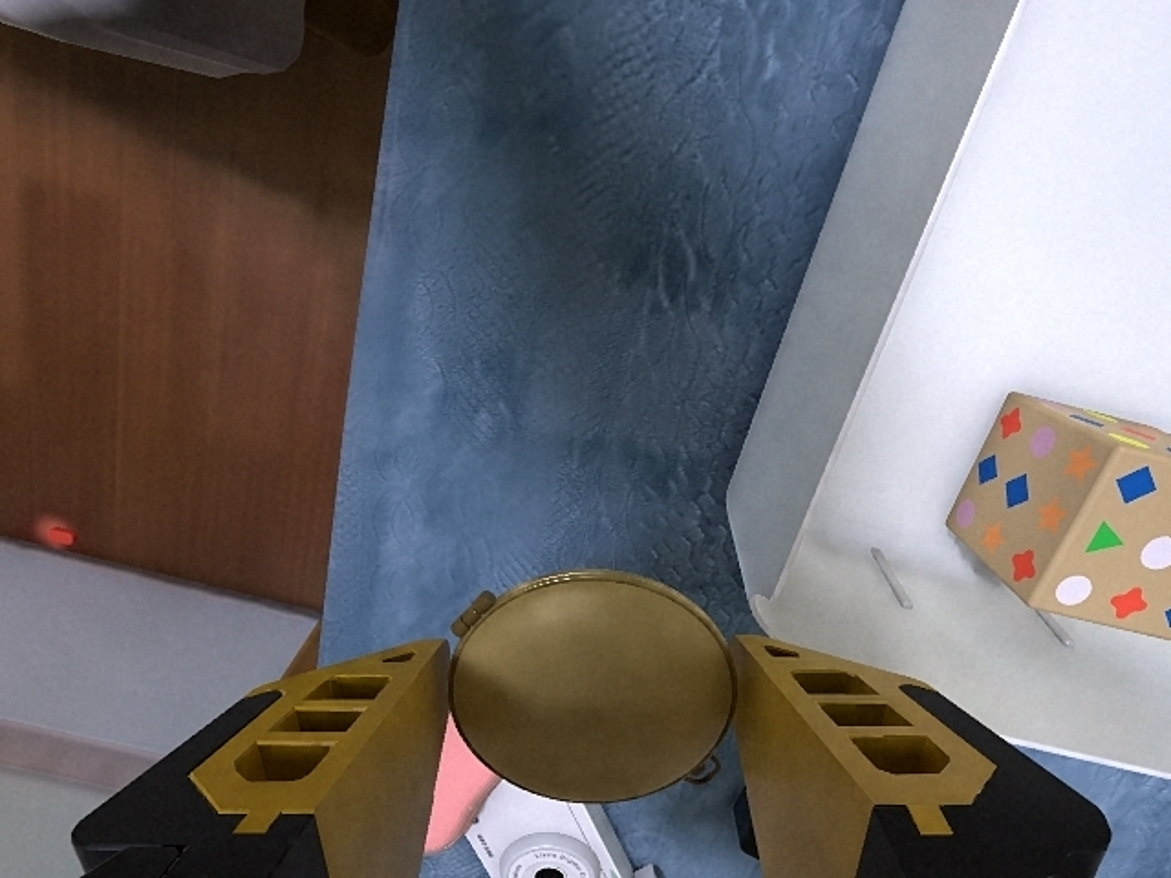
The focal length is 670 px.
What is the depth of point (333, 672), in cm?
11.6
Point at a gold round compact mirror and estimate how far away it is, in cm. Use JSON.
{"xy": [588, 681], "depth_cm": 12.1}
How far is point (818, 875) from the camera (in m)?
0.092
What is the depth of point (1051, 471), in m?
0.208
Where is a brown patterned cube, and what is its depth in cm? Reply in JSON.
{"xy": [1076, 507], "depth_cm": 19.5}
